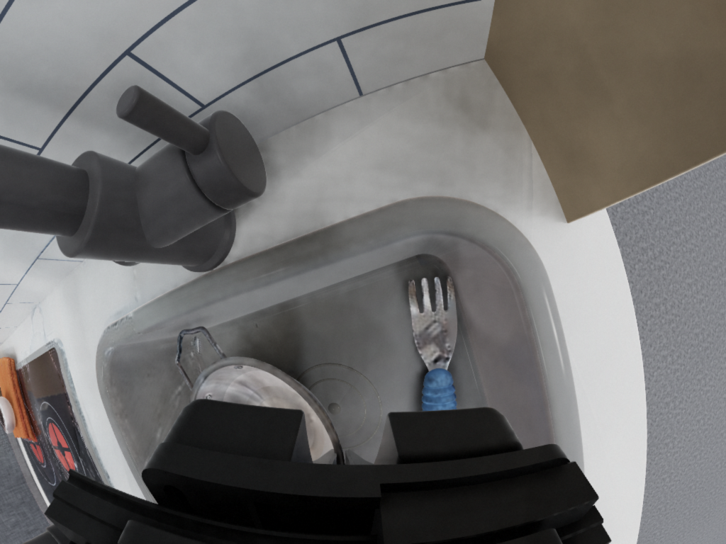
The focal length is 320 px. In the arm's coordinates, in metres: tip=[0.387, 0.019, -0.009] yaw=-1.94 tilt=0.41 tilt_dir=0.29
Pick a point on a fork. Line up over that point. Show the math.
Fork: at (439, 345)
Where the gripper would land: (357, 423)
Offset right in the image ≈ 0.043 m
Offset up in the image ≈ 0.054 m
Image right, in the arm's axes = (cos(yaw), sin(yaw)) = (cos(-1.94), sin(-1.94)) = (-0.361, -0.933)
Image up, in the arm's axes = (-sin(yaw), cos(yaw)) = (0.933, -0.361)
Move = offset right · image right + offset up · image up = 0.043 · (-0.361, -0.933) + 0.054 · (0.933, -0.361) = (0.035, -0.060) m
New position = tip + move = (0.387, 0.019) + (0.035, -0.060) = (0.422, -0.041) m
Distance to move = √(0.035² + (-0.060)²) = 0.069 m
Lined up before moving (within 0.02 m)? 0.069 ≥ 0.02, so no
